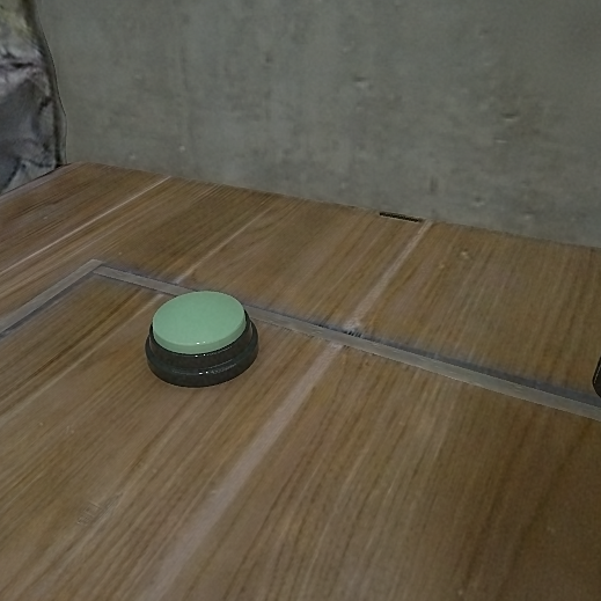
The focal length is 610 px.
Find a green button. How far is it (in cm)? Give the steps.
Pixel: (182, 335)
Endpoints: (144, 347), (256, 331)
Apparent size = sqrt((256 - 144)^2 + (347 - 331)^2) = 113 px
True size ≈ 8.6 cm
Depth = focal length * true size / apparent size = 610 * 8.6 / 113 = 46.4 cm
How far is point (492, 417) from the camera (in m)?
0.397
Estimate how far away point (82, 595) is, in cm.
31.2
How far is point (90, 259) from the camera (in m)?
0.624
